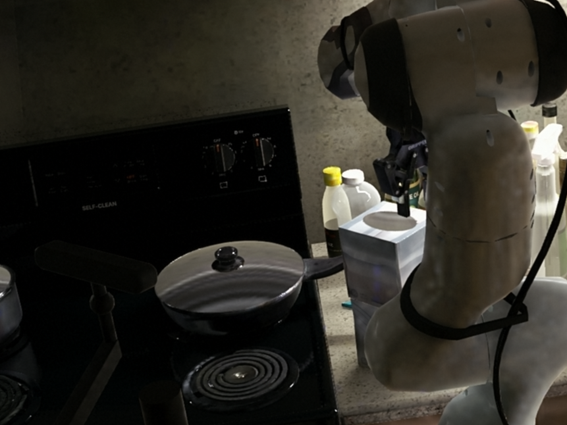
the black frying pan @ (218, 325) distance to camera ... 6 ft
the spot at pixel (20, 142) depth from viewpoint ... 7 ft
the spot at pixel (5, 80) depth from viewpoint ... 7 ft
